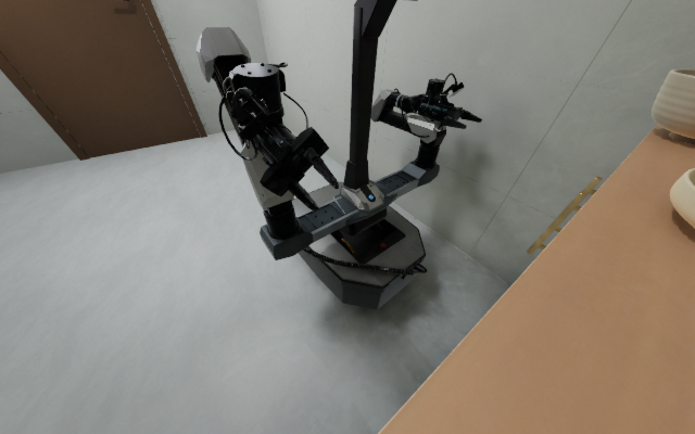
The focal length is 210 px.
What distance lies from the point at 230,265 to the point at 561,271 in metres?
1.191

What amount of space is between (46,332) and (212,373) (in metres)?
0.700

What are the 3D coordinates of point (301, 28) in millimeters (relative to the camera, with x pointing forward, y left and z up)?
(1561, 335, 1369)

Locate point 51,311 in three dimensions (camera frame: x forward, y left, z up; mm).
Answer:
(878, 1210, -389)

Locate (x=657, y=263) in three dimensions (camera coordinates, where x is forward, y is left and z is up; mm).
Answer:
(143, -207, -31)

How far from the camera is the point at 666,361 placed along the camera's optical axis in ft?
0.329

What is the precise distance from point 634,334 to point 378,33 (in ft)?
2.161

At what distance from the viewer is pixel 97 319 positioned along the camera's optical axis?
0.860 metres

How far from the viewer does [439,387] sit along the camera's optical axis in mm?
91

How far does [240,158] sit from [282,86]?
1820mm

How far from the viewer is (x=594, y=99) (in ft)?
1.970

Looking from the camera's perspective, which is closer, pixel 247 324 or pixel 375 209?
pixel 375 209

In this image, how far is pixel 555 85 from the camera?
651 millimetres

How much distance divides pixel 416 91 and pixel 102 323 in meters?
1.659

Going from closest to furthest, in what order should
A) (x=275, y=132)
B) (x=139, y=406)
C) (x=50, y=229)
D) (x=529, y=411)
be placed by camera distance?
(x=529, y=411) → (x=275, y=132) → (x=139, y=406) → (x=50, y=229)

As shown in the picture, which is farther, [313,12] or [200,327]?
[313,12]

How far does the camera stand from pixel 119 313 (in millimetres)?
881

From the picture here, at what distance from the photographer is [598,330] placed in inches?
4.34

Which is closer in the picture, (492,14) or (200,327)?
(492,14)

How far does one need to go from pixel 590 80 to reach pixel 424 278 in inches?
33.85

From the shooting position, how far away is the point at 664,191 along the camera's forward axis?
20.8 cm

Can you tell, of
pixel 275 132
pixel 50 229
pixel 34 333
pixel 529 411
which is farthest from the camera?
pixel 50 229

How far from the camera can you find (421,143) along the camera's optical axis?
34.49 inches
